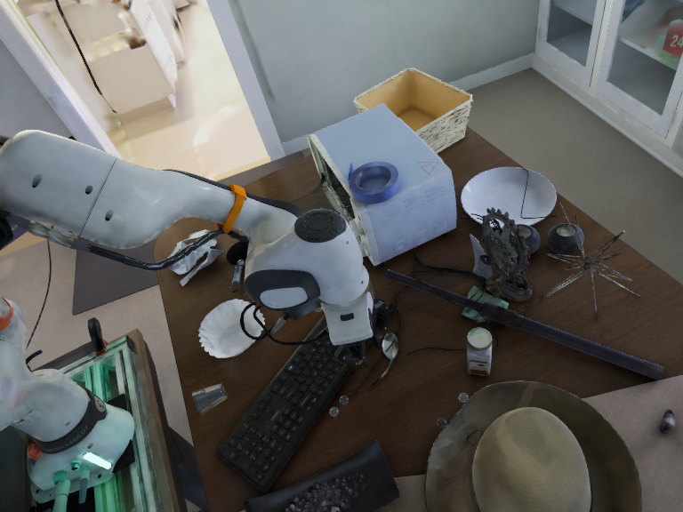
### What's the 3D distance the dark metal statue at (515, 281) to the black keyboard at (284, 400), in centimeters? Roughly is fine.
Around 53cm

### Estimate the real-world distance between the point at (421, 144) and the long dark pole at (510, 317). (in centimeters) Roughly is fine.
Around 44cm

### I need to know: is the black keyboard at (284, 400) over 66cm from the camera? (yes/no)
Yes

